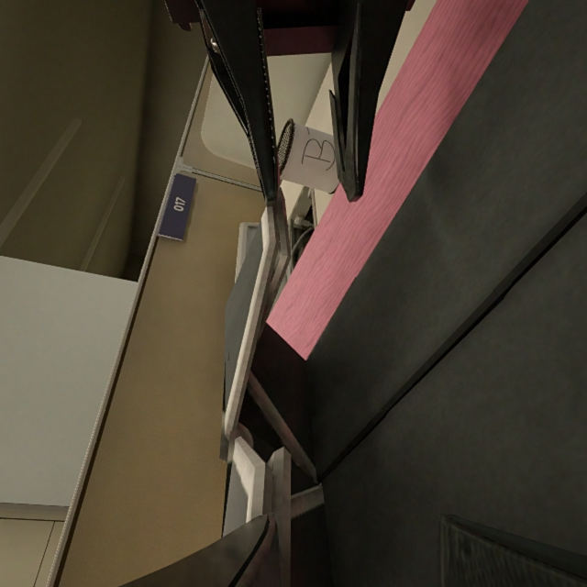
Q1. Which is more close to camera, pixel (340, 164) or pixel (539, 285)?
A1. Pixel (539, 285).

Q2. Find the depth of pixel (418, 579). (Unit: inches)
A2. Roughly 4.9 inches.

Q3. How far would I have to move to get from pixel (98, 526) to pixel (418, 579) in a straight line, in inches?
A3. Roughly 20.4 inches.

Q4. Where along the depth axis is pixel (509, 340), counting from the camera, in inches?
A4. Roughly 4.4 inches.

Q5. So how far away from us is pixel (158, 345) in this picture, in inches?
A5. Roughly 27.2 inches.

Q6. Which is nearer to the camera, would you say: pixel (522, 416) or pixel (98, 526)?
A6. Pixel (522, 416).

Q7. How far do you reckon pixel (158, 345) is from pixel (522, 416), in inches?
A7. Roughly 25.9 inches.

